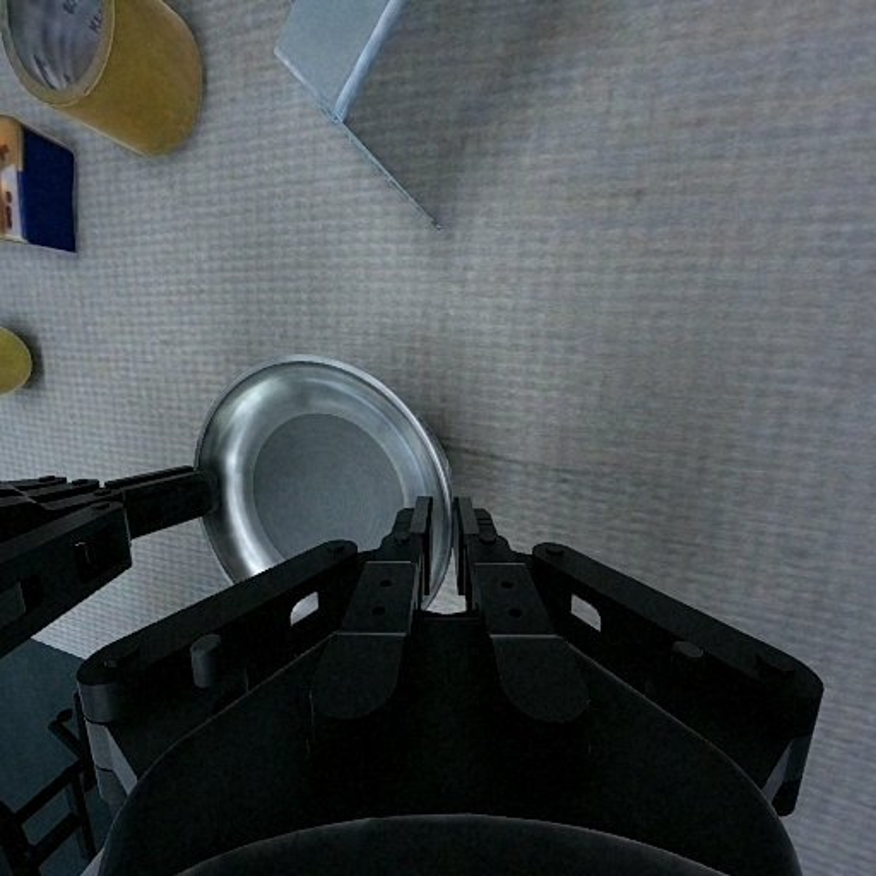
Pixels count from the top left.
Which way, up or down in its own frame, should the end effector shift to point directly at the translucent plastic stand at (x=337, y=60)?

up

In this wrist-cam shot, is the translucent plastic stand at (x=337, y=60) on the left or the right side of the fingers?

left

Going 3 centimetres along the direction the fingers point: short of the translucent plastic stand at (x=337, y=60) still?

no

